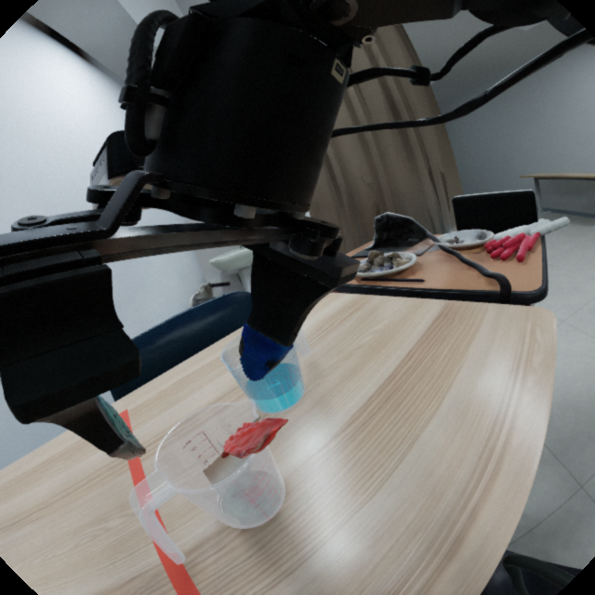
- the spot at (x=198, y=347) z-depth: 64.1 cm.
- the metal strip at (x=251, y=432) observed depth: 10.1 cm.
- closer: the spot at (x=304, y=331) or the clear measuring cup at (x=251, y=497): The clear measuring cup at (x=251, y=497).
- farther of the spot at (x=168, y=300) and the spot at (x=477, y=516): The spot at (x=168, y=300).
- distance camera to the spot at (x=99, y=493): 21.9 cm.
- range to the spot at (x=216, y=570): 13.3 cm.
